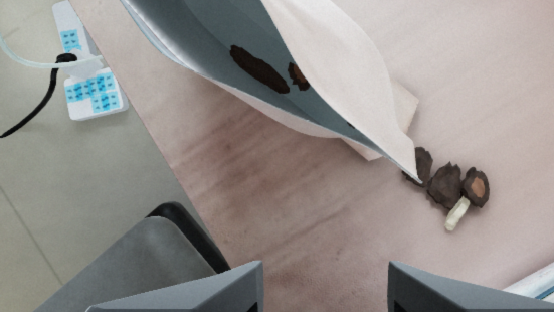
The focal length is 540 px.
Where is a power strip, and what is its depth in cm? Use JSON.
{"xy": [88, 102], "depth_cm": 95.3}
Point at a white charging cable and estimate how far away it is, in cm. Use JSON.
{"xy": [77, 62], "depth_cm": 61.3}
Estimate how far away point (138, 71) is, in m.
0.39
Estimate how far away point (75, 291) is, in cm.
80.5
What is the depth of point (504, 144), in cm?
38.8
